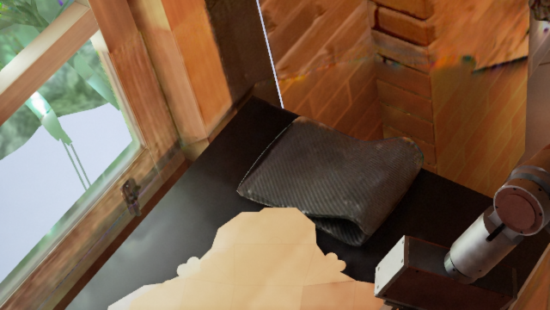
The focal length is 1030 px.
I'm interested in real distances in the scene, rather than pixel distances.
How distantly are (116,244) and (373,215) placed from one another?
484mm

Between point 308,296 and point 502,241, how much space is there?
0.344 metres

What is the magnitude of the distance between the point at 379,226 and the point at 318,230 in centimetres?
9.0

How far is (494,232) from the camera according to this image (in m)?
1.171

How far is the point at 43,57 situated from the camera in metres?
1.429

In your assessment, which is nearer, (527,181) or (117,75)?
(527,181)

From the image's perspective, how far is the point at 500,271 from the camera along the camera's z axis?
1254 mm

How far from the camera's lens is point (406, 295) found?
49.57 inches

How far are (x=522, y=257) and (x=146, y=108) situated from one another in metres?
0.638

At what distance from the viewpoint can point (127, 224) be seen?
68.80 inches

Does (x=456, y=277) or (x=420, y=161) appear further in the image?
(x=420, y=161)

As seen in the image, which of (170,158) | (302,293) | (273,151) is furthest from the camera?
(170,158)

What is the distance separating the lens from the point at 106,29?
1.515 meters

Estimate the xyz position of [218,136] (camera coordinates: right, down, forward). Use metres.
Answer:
(-0.091, -0.030, 1.666)

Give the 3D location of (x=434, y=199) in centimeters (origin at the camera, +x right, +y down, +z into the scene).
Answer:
(23.5, 6.5, 151.8)

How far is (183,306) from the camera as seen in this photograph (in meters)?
1.428

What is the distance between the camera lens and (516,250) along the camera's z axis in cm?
144.1
